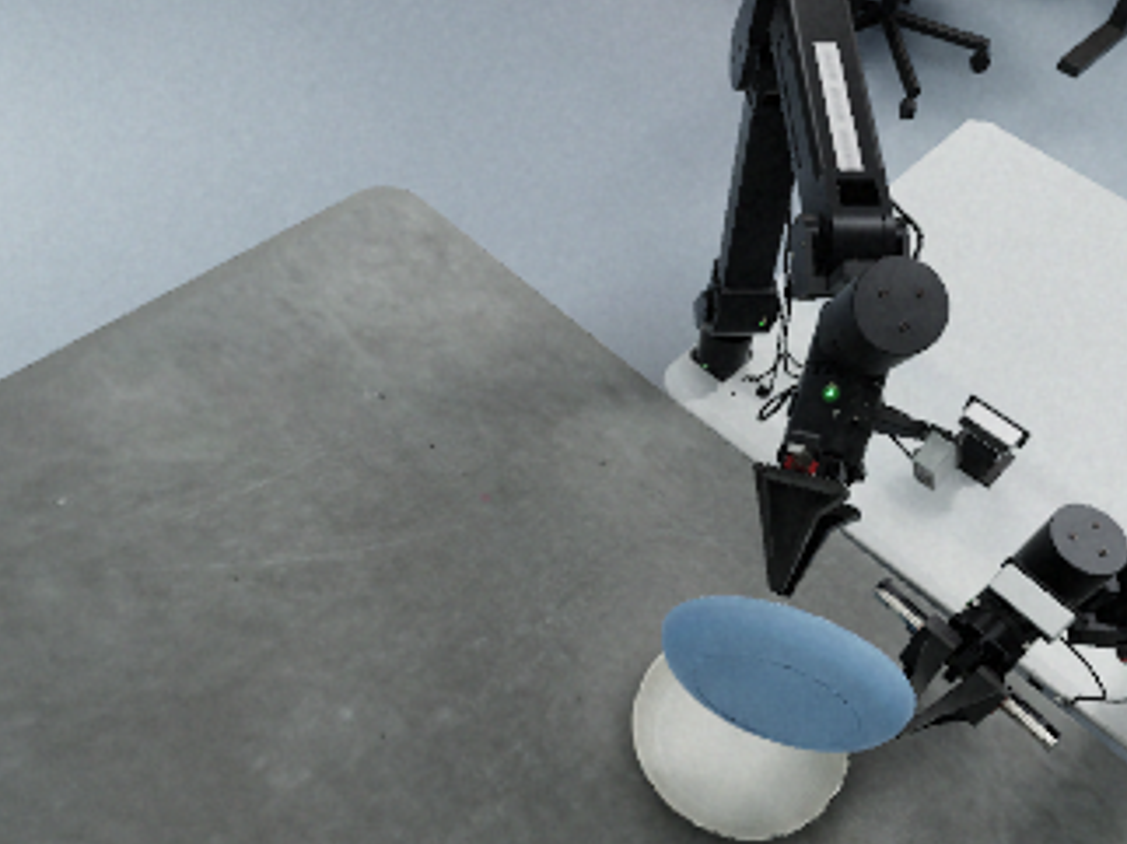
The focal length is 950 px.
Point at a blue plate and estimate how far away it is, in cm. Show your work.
Pixel: (764, 677)
Edge pixels: (661, 634), (913, 717)
Apparent size = sqrt((913 - 661)^2 + (717 - 634)^2) = 265 px
Actual size ≈ 18.9 cm
Depth = focal length * actual size / apparent size = 950 * 18.9 / 265 = 67.8 cm
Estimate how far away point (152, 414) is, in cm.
101.3
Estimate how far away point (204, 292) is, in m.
1.109
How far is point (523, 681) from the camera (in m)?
0.894
